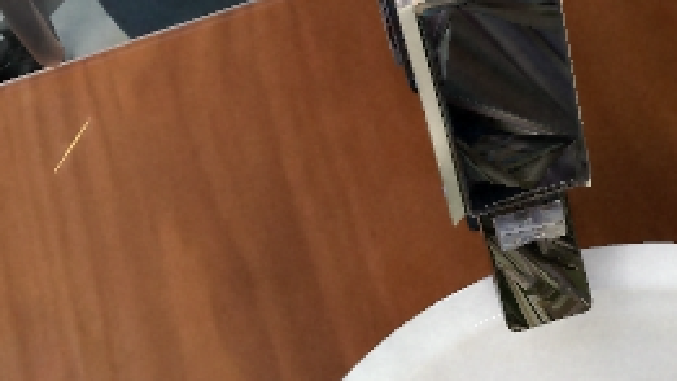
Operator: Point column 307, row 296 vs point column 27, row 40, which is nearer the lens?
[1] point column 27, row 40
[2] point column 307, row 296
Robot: 1
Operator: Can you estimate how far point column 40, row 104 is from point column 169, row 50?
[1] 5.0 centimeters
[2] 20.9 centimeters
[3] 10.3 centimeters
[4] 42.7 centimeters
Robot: 1
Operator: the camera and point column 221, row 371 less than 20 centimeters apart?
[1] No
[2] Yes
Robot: 1
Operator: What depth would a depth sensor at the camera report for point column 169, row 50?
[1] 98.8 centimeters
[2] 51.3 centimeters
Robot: 2
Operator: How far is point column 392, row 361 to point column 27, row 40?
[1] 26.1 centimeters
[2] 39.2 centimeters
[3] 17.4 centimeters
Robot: 3
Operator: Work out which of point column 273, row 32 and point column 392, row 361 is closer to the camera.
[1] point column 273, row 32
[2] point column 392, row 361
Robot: 2
